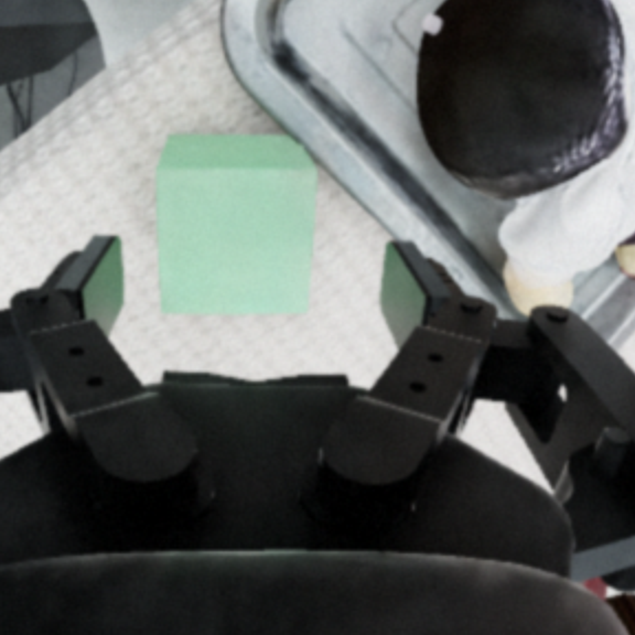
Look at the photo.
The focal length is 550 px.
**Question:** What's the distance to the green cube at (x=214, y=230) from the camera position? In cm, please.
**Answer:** 16.5

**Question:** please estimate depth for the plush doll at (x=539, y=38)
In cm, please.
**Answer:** 13.4

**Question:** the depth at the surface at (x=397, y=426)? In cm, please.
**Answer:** 6.9

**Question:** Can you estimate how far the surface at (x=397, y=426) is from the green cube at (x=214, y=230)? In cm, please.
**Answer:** 11.3

